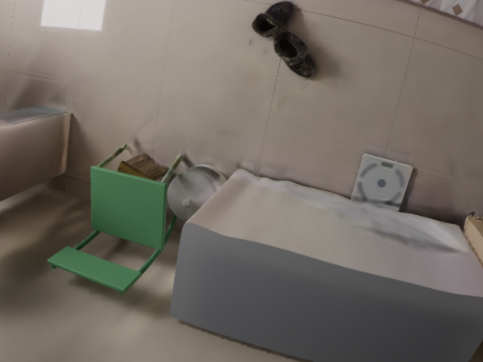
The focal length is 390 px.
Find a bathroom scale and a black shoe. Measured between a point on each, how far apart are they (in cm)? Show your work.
Bathroom scale: at (388, 192), depth ≈ 179.9 cm
Black shoe: at (292, 49), depth ≈ 175.6 cm
Offset in the image plane ≈ 83.6 cm
Depth offset = 179.9 − 175.6 = 4.3 cm
Straight-line distance = √(offset in the image plane² + depth offset²) = √(83.6² + 4.3²) = 83.7 cm
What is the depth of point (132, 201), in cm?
171.8
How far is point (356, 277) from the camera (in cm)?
121.7
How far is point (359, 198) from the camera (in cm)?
184.9
